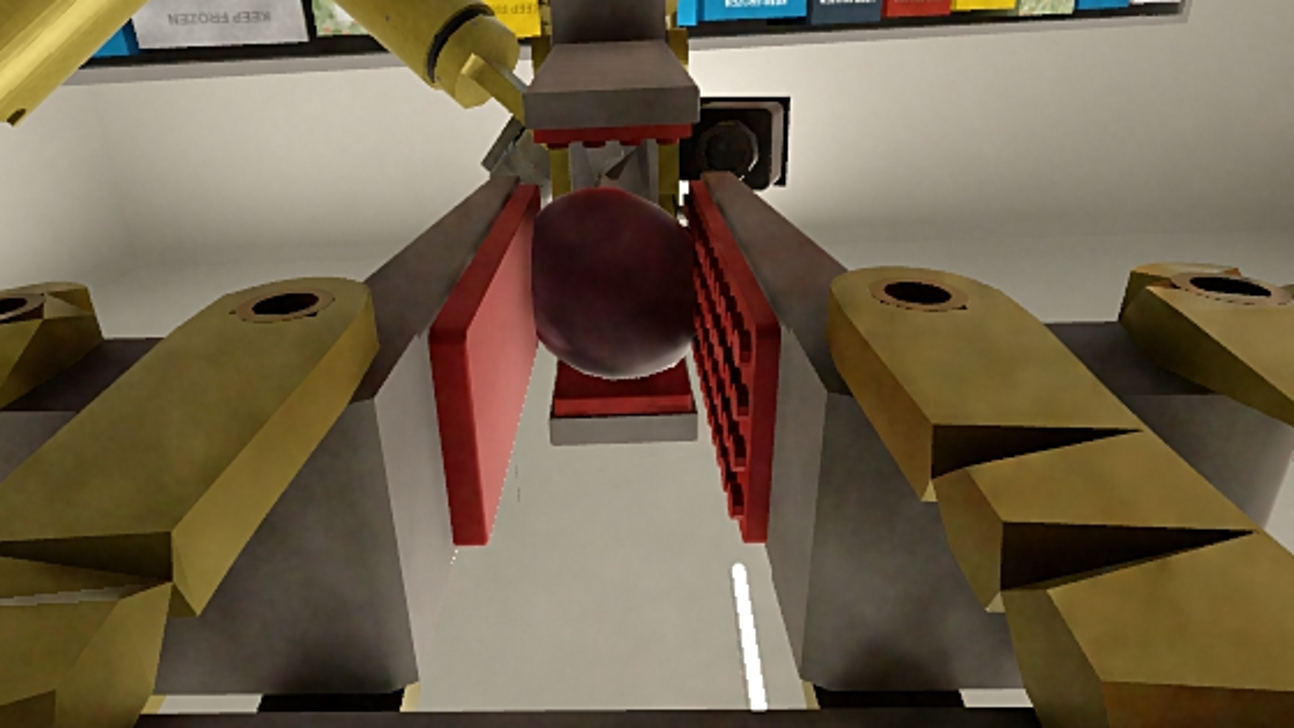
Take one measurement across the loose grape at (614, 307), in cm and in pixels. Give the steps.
Physical size ≈ 2.6 cm
Edge pixels: (614, 187), (614, 378)
Size in the image = 378 − 187 = 191 px
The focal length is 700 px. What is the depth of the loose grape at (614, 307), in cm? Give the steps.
Distance from the camera = focal length × physical size ÷ size in the image = 700 × 2.6 ÷ 191 = 9.5 cm
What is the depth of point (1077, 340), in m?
0.048
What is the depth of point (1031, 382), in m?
0.034
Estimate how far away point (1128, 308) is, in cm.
4.7
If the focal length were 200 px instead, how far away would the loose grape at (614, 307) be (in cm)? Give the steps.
Distance from the camera = focal length × physical size ÷ size in the image = 200 × 2.6 ÷ 191 = 2.7 cm
